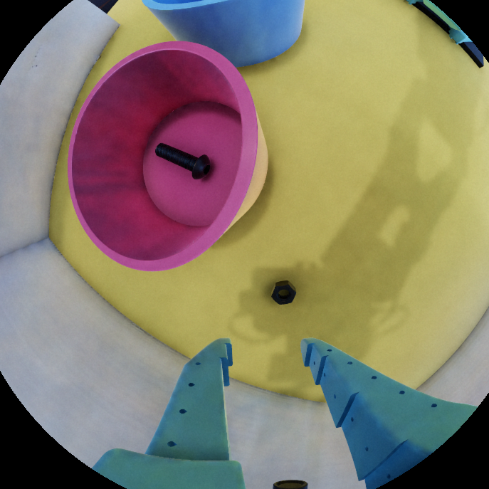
Looking at the picture, what's the actual width of the black nut seen at x=285, y=299 (mm)? Number only.
=> 15
So which is further, the black nut seen at x=285, y=299 or the round pink container seen at x=178, y=94?
=> black nut
Please report the distance between the lens and the black bolt seen at x=191, y=165. (in mm) Number only.
=> 92
